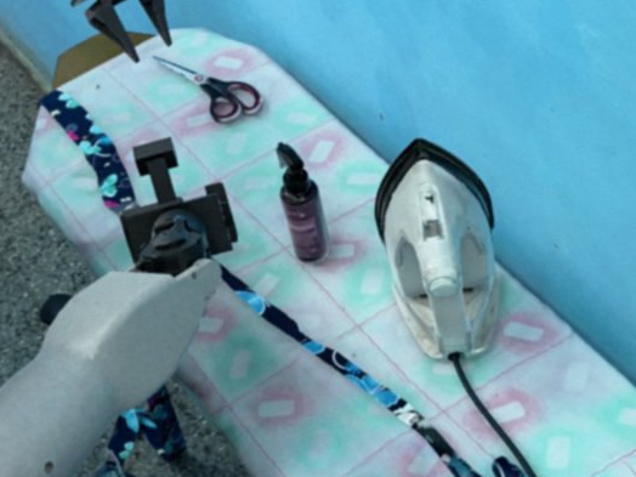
how wide is the clothes iron seen at column 447, row 299, more than 0.3 metres? Answer yes or no.
No
Tell me the distance from the camera to the purple spray bottle seen at column 299, row 217. In m, please. Round it.
1.8 metres
What is the depth value of the scissors seen at column 217, row 91? In m, please. Round it.
2.1 metres
